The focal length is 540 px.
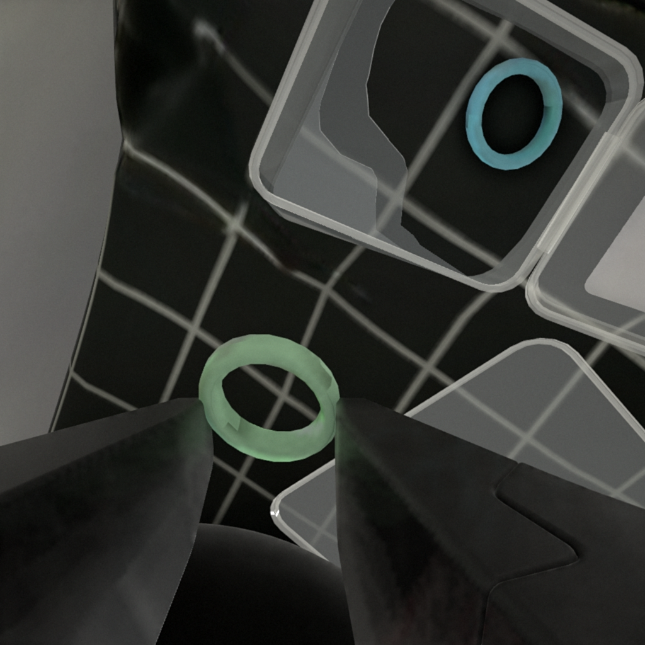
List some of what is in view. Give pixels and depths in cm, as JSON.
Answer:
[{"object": "small clear hinged box", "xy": [327, 116], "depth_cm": 11.5}, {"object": "green rubber band", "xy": [222, 363], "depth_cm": 6.8}, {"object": "blue rubber band", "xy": [542, 78], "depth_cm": 10.2}]

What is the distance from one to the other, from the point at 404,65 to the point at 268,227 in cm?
4.7

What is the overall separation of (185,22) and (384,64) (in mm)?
43

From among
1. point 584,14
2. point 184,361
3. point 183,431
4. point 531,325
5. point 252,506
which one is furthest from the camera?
point 252,506

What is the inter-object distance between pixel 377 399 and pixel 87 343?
88 millimetres

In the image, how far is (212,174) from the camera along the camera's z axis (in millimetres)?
127

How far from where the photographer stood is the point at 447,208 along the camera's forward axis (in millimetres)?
121

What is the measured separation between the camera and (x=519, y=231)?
12.1cm

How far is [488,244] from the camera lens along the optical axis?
12.4cm

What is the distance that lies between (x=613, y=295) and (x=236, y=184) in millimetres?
89

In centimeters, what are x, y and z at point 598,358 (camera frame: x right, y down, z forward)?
(7.1, 0.9, 13.9)

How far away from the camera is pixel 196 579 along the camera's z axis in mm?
120

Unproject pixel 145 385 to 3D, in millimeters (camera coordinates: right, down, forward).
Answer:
(-54, 19, 165)

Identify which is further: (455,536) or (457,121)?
(457,121)

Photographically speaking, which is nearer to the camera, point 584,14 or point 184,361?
point 584,14

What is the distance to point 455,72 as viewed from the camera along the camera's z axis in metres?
0.108

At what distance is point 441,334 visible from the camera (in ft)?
0.468

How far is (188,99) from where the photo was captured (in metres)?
0.119
